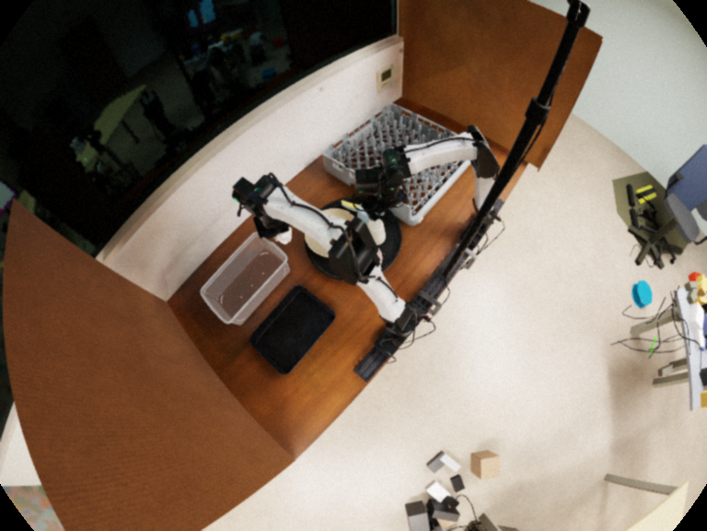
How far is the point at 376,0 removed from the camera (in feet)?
2.855

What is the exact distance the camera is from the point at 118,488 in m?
0.201

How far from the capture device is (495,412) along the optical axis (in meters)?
1.381

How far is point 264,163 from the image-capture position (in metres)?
1.038

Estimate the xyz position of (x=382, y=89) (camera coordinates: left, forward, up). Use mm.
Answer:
(-146, 1253, 884)

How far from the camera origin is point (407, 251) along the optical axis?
3.386 feet

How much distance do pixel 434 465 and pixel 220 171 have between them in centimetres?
172.4

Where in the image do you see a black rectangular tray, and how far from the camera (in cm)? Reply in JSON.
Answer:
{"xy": [298, 333], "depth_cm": 93.3}

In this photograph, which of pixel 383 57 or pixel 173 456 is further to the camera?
pixel 383 57

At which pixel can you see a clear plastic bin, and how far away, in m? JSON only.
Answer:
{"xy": [237, 294], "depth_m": 1.007}

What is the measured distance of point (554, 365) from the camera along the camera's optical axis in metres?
1.443

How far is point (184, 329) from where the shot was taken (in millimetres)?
967

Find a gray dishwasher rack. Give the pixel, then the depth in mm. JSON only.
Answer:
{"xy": [397, 116], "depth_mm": 1313}

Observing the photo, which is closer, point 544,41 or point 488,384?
point 544,41

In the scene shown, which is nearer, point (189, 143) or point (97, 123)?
point (97, 123)

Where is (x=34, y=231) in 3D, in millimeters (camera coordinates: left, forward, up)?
(772, 375, 81)

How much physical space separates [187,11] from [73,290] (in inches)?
30.32

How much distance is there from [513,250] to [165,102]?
81.78 inches

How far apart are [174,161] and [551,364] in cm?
219.9

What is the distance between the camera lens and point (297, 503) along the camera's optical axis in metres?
1.240
